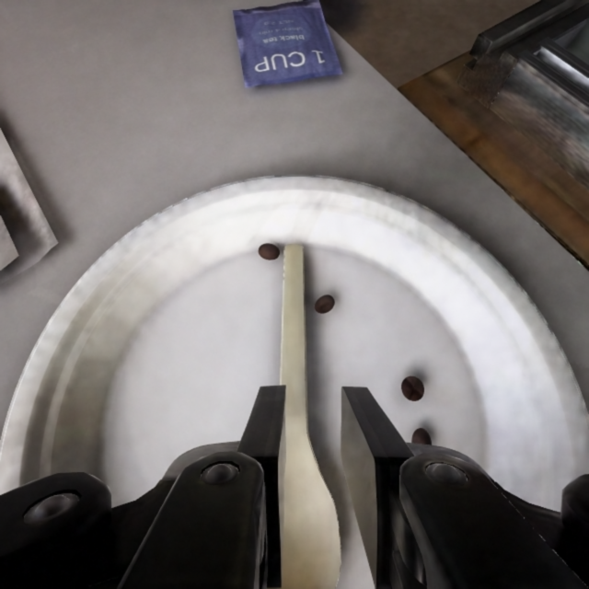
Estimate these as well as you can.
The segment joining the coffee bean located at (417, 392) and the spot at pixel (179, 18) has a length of 29.9cm.
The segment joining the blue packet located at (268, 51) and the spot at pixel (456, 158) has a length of 14.1cm.
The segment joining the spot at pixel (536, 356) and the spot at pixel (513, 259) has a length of 5.8cm.
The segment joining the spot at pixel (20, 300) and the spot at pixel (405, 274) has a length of 19.3cm.
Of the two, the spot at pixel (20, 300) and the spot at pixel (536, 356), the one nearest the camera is the spot at pixel (536, 356).
